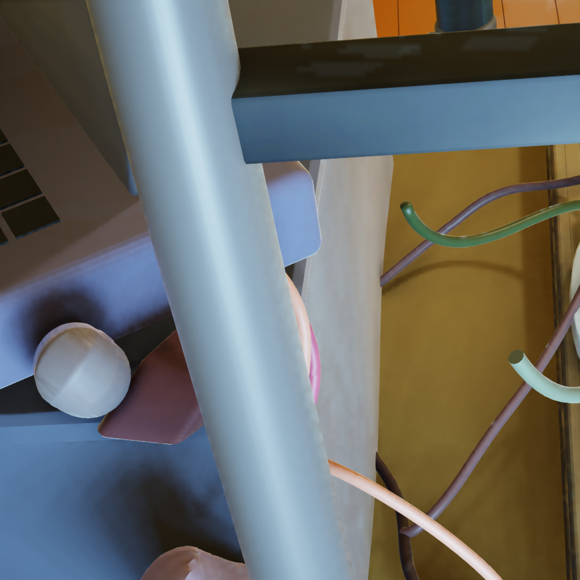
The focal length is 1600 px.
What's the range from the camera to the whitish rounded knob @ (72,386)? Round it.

approximately 53 cm

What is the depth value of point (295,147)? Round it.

approximately 35 cm

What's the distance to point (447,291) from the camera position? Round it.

approximately 86 cm

